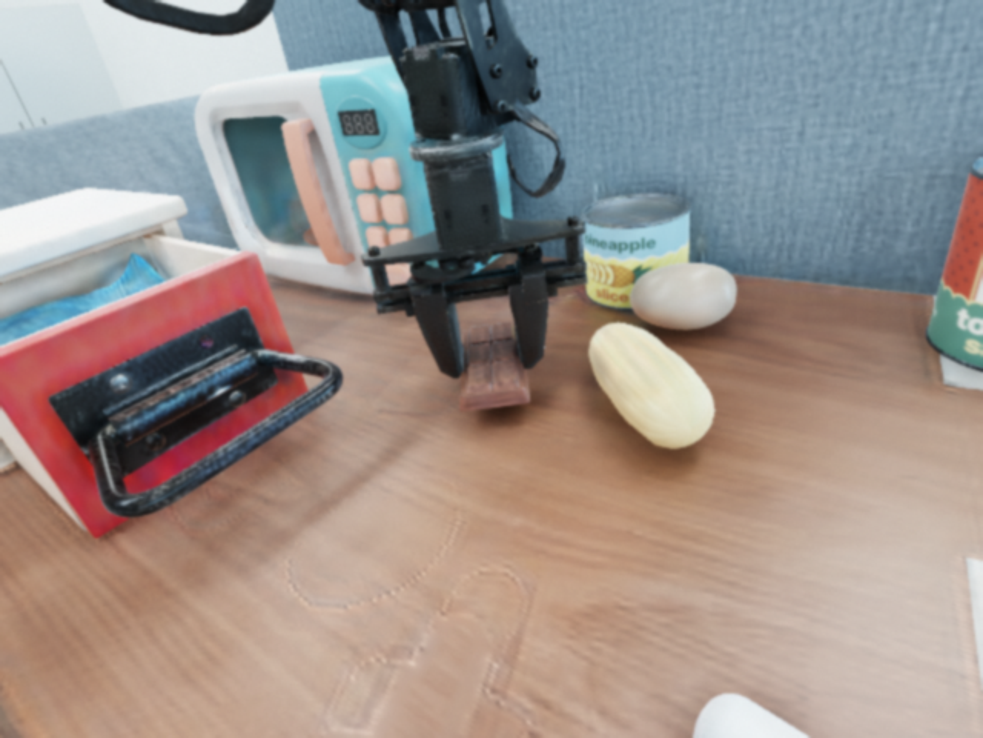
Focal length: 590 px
> Wider than 2in? I mean the pale yellow ribbed vegetable.
no
> Estimate the distance between the camera and the beige potato. Use inches. Just the number.
12.1
> Range to the brown chocolate bar in inches? Just the number.
10.7
> Need the beige potato's length. Use inches. Just the number.
2.2
> Okay, the white drawer cabinet versus the red fronted drawer near [108, 380]: which one's closer to the camera?
red fronted drawer
> distance from the brown chocolate bar near [503, 378] to the beige potato near [710, 294] in inches? Just the number.
4.9
> Can you estimate how wide the beige potato actually is in inches? Just the number.
1.4
